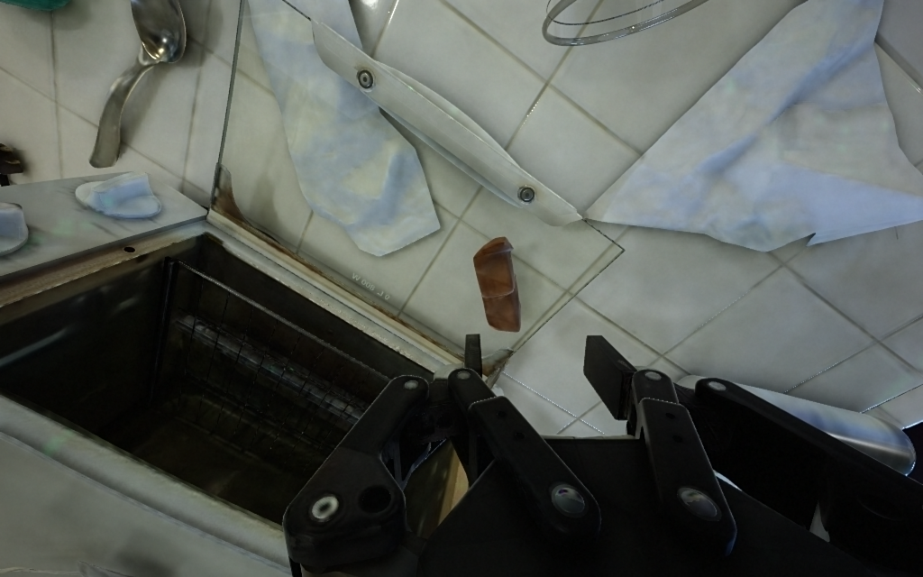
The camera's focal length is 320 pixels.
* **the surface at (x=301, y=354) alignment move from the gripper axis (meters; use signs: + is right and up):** (-0.194, -0.071)
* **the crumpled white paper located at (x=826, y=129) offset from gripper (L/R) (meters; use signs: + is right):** 0.181
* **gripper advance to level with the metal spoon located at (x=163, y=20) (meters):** 0.112
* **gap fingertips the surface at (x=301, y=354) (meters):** 0.245
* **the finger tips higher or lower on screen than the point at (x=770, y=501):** higher
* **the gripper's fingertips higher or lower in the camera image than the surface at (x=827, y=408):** higher
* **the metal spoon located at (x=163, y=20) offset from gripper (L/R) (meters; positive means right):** -0.247
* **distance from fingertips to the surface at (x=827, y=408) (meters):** 0.297
